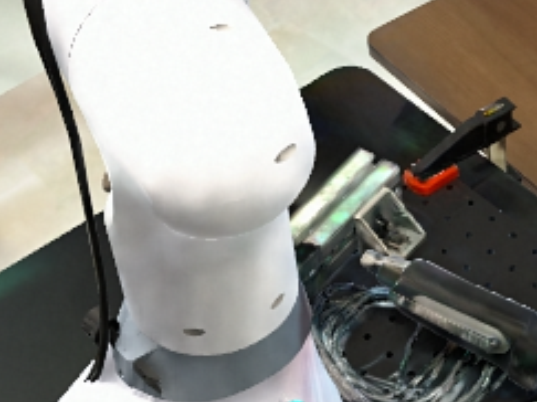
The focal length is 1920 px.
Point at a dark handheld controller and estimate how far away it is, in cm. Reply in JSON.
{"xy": [456, 321], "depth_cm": 136.7}
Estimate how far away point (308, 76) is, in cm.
281.3
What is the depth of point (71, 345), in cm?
145.8
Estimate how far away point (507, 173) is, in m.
1.56
